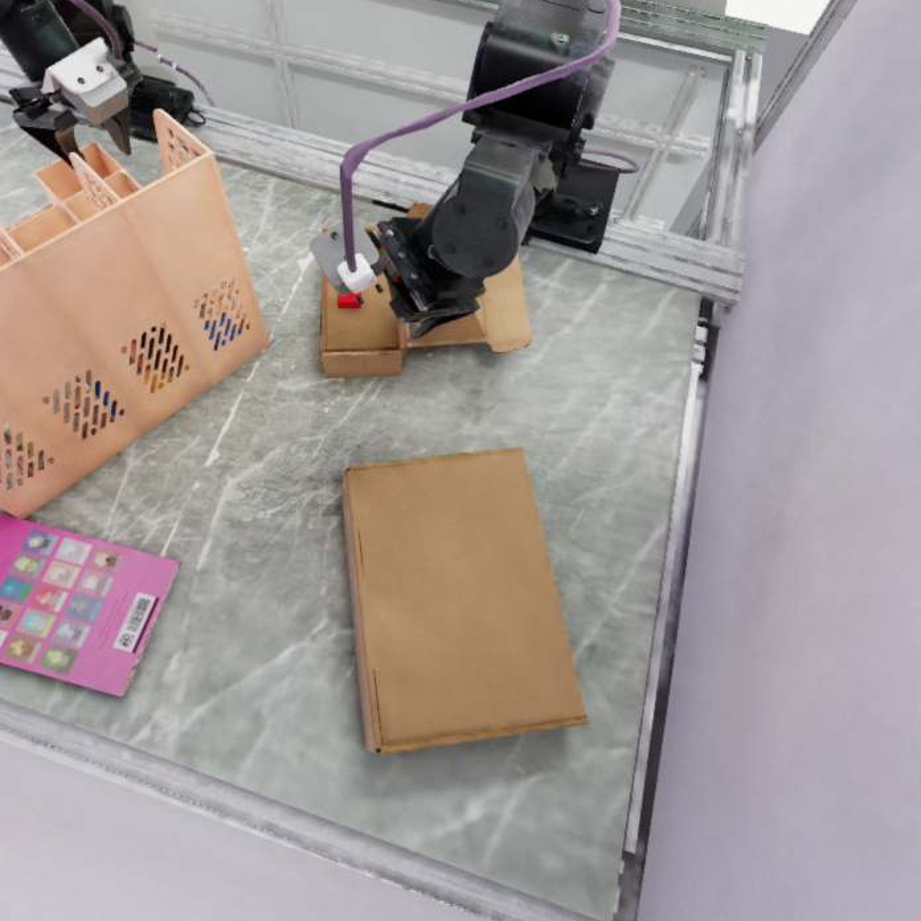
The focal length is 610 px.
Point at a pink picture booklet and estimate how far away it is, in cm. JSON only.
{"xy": [25, 621], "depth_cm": 58.5}
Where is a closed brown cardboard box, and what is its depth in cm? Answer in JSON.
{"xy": [437, 670], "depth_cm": 53.4}
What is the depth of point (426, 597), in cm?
56.0
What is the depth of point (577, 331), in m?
0.768
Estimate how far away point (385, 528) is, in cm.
58.6
